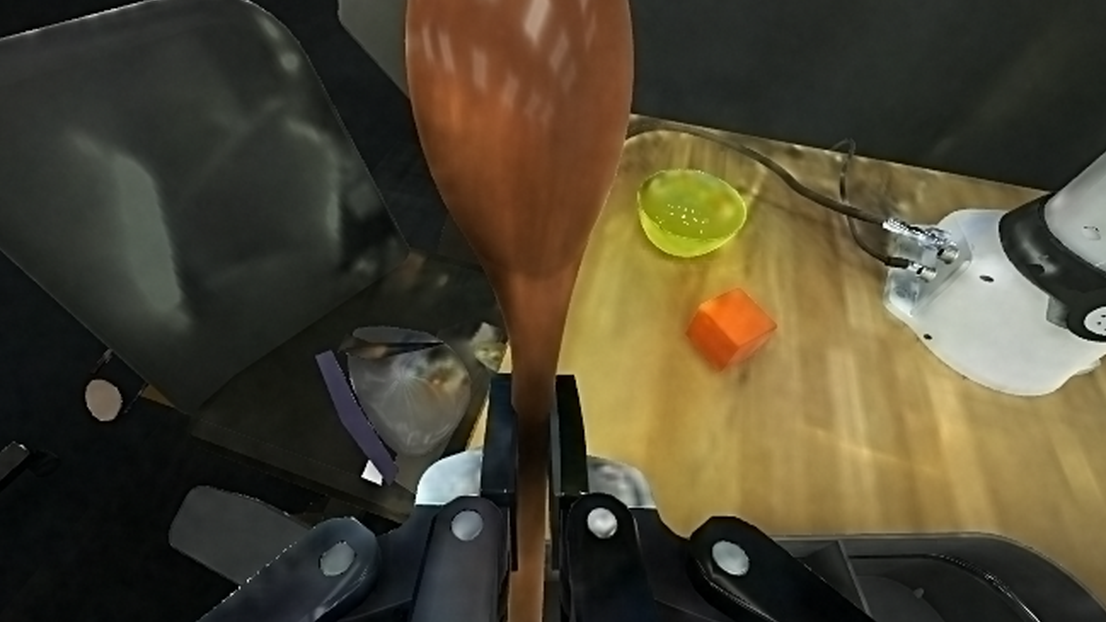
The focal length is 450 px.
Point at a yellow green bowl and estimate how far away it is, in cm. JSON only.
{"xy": [696, 215], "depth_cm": 56.0}
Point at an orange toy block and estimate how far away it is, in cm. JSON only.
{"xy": [723, 319], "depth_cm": 41.2}
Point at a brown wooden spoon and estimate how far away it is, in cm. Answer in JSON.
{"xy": [510, 184], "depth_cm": 7.0}
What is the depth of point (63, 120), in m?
0.496
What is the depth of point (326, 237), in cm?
70.9
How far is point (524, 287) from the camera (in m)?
0.083
